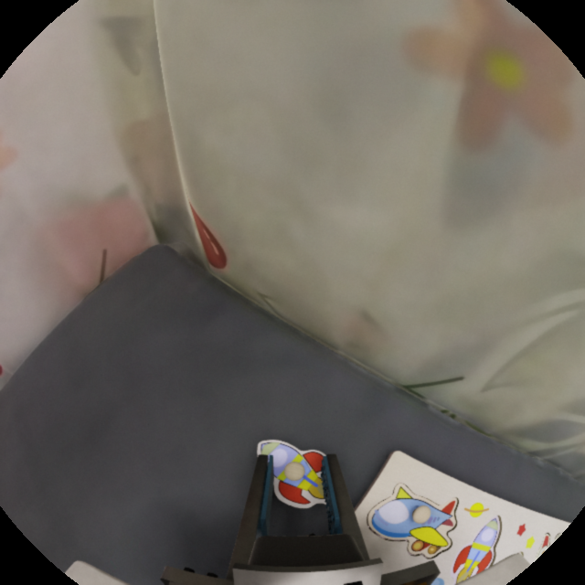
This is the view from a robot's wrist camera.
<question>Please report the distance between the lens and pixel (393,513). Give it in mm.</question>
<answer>That's 111 millimeters.</answer>
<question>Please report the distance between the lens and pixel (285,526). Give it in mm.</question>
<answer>That's 115 millimeters.</answer>
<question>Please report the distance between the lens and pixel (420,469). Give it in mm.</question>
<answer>That's 130 millimeters.</answer>
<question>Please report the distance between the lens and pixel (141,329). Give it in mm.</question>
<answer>That's 216 millimeters.</answer>
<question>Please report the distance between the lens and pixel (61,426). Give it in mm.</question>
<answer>That's 140 millimeters.</answer>
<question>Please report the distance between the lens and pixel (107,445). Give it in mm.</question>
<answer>That's 140 millimeters.</answer>
